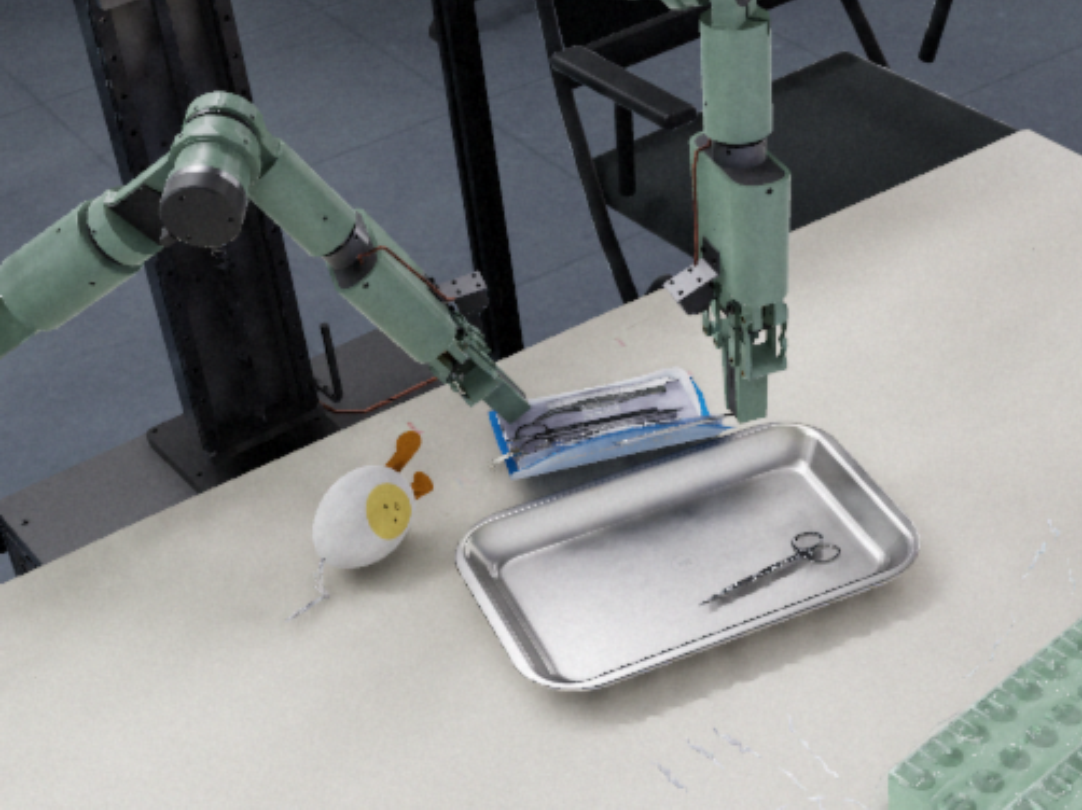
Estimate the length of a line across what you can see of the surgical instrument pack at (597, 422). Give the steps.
True size ≈ 16.9 cm
Edges: (498, 444), (704, 399)
Apparent size = √((704 − 498)² + (444 − 399)²) = 211 px
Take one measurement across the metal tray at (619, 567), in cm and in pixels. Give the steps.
True size ≈ 30.7 cm
Edges: (487, 621), (881, 487)
Apparent size = √((881 − 487)² + (621 − 487)²) = 416 px
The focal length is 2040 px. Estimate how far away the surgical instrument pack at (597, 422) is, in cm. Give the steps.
Distance from the camera = focal length × true size ÷ apparent size = 2040 × 16.9 ÷ 211 = 163.4 cm
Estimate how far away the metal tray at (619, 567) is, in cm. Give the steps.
Distance from the camera = focal length × true size ÷ apparent size = 2040 × 30.7 ÷ 416 = 150.5 cm
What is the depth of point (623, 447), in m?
1.571
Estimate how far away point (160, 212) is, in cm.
137.9
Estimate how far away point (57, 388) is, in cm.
310.1
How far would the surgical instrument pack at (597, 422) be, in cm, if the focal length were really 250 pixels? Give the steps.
Distance from the camera = focal length × true size ÷ apparent size = 250 × 16.9 ÷ 211 = 20.0 cm
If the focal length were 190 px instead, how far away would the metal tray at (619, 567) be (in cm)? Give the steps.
Distance from the camera = focal length × true size ÷ apparent size = 190 × 30.7 ÷ 416 = 14.0 cm
